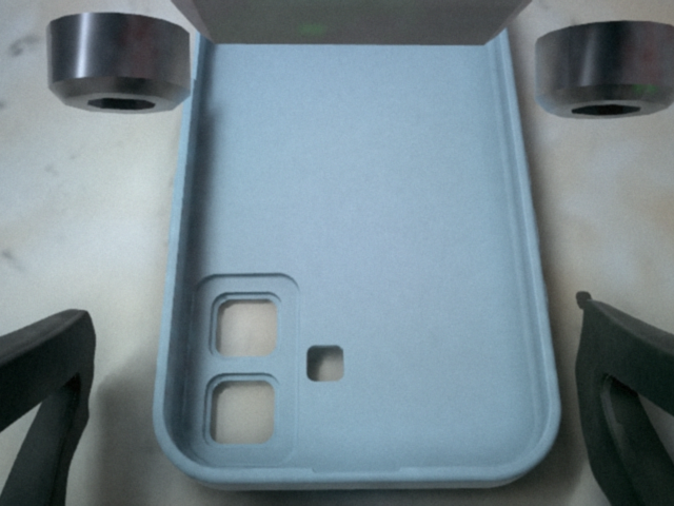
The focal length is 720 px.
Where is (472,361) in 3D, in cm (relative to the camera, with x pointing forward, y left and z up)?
(14.2, -2.7, -2.1)

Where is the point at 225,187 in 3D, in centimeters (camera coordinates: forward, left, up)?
(16.1, 2.5, 1.5)

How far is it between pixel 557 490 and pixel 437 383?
3.0 cm

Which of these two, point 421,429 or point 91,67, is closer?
point 91,67

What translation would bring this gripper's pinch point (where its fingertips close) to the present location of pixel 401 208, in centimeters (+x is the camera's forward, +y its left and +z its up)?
(1.8, -1.4, 2.8)

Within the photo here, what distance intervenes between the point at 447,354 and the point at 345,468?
0.097ft

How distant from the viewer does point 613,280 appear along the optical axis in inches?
6.03

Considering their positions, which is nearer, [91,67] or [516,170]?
[91,67]

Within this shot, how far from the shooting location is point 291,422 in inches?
5.48

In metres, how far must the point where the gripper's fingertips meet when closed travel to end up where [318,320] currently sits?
0.009

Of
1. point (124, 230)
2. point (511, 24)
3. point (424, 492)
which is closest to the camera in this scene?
point (424, 492)

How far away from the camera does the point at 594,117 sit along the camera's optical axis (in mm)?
31

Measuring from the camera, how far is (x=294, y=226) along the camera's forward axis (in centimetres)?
15.6

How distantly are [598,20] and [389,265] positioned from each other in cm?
8.8

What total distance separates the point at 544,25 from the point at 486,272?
2.84 inches

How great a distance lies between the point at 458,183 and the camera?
16.0cm

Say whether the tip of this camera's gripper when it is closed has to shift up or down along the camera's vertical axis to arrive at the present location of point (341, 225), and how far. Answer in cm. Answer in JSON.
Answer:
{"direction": "up", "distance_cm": 2.5}

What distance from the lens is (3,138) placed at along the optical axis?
0.172 metres

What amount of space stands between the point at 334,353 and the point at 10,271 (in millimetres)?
74

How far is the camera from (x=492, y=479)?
4.90 inches

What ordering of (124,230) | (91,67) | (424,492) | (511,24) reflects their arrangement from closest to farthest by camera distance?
1. (91,67)
2. (424,492)
3. (124,230)
4. (511,24)

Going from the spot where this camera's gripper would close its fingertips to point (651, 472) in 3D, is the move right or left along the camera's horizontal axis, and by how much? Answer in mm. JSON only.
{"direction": "right", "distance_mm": 53}

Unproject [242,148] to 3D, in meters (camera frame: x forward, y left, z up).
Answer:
(0.165, 0.022, 0.024)

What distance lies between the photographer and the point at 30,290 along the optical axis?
0.156 meters

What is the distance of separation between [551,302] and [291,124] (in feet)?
0.231

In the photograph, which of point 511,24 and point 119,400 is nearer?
point 119,400

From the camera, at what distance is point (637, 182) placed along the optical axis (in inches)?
6.41
